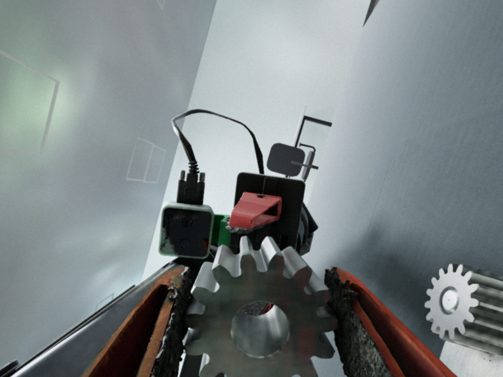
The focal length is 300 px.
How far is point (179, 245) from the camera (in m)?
0.24
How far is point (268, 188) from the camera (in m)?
0.22
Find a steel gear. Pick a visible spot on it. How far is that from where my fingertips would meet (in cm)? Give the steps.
Where the fingertips would meet: at (258, 293), depth ≈ 9.7 cm
Steel gear: at (480, 290), depth ≈ 14.6 cm
Ahead = object depth - fingertip depth = 14.6 - 9.7 = 4.9 cm
Right of the fingertips ≈ 11.3 cm
Down from the fingertips ≈ 1.3 cm
Distance = sqrt(ahead^2 + right^2 + down^2) = sqrt(4.9^2 + 11.3^2 + 1.3^2) = 12.4 cm
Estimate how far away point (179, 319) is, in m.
0.08
